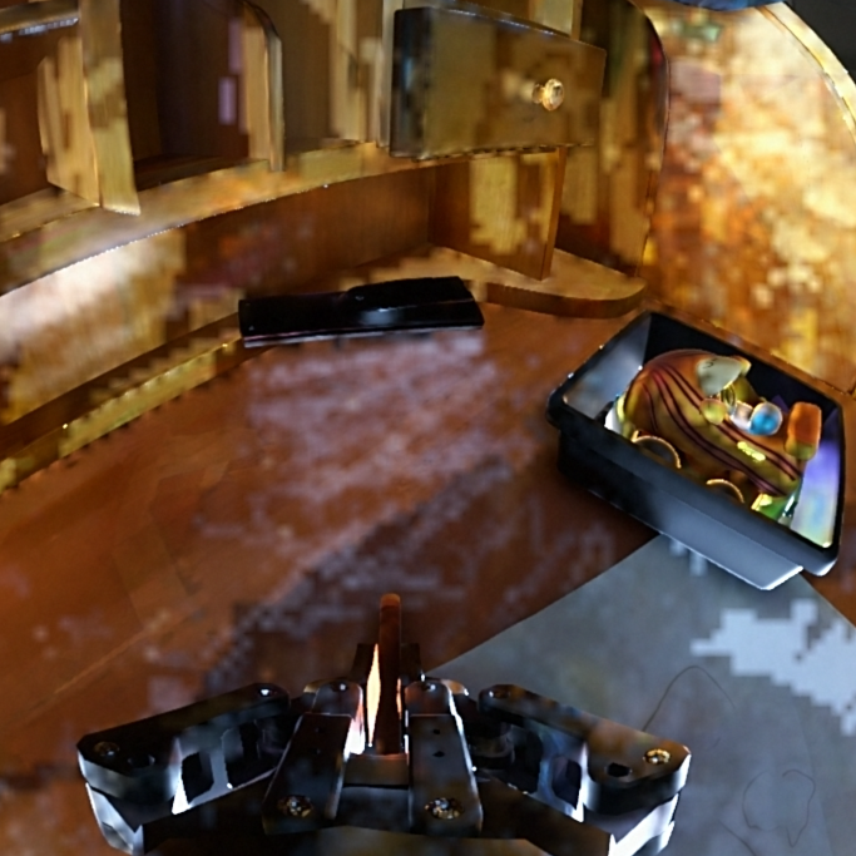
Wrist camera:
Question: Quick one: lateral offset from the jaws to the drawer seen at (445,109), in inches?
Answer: right 1in

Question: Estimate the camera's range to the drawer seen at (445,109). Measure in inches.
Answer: around 9in

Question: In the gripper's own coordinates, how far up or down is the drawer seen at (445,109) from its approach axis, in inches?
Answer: up 10in

